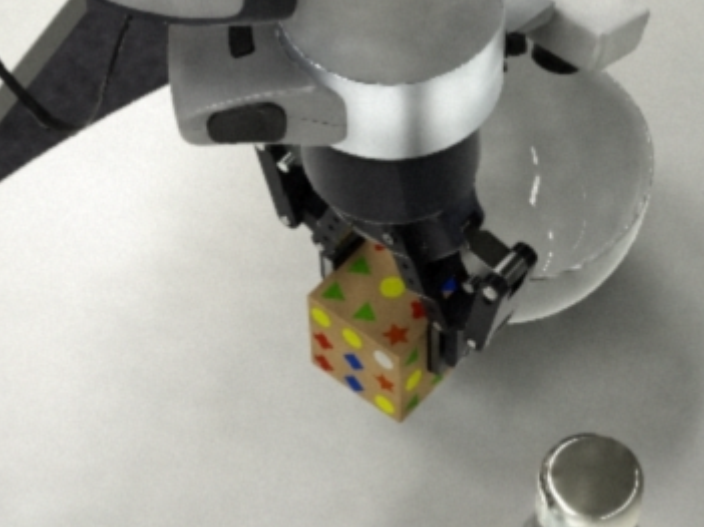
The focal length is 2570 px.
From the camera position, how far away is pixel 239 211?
1.32 m

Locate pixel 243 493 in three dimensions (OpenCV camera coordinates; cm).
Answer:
(-5.1, 10.9, 122.0)

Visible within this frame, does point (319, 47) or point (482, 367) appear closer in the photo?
point (319, 47)

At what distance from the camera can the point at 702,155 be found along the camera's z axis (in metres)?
1.34

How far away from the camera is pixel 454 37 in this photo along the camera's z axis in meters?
0.95

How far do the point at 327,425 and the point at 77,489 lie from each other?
0.407 feet

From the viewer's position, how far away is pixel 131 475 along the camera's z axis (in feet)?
4.02

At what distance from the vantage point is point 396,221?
1.04 metres

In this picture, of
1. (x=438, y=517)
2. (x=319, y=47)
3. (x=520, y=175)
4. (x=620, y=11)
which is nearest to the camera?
(x=319, y=47)

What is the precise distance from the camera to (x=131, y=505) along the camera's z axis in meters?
1.22

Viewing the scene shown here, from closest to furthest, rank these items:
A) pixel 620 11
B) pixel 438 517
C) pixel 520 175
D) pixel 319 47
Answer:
1. pixel 319 47
2. pixel 620 11
3. pixel 438 517
4. pixel 520 175

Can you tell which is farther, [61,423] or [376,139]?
[61,423]

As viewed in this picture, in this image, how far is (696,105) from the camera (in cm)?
135.5

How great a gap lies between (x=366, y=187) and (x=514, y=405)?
256 millimetres

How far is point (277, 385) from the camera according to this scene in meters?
1.25

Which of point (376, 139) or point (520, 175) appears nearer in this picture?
point (376, 139)

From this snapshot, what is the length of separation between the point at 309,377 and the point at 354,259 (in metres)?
0.12

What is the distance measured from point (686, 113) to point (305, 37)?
434 millimetres

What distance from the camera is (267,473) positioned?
1.23 metres

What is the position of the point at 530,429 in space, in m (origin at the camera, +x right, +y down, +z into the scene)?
(0.086, 0.080, 1.240)

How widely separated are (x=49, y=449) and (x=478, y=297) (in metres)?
0.27

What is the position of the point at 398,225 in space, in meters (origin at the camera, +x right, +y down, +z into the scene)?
(0.019, -0.016, 1.069)

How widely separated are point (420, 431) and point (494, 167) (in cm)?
15.5
